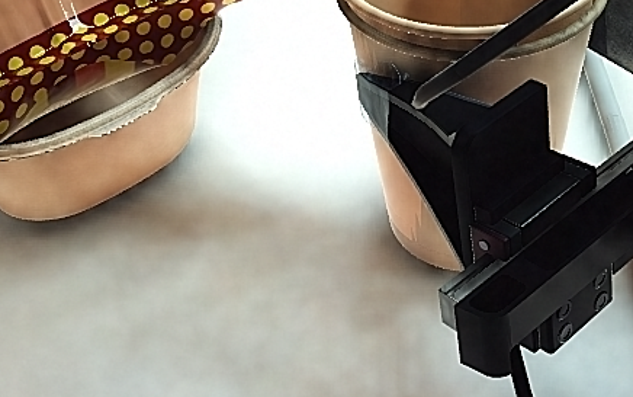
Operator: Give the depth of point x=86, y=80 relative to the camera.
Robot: Point x=86, y=80 lies at roughly 37.3 cm from the camera.
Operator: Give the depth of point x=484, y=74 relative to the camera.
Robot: Point x=484, y=74 lies at roughly 28.4 cm from the camera.
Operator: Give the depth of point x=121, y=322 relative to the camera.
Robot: Point x=121, y=322 lies at roughly 35.1 cm from the camera.
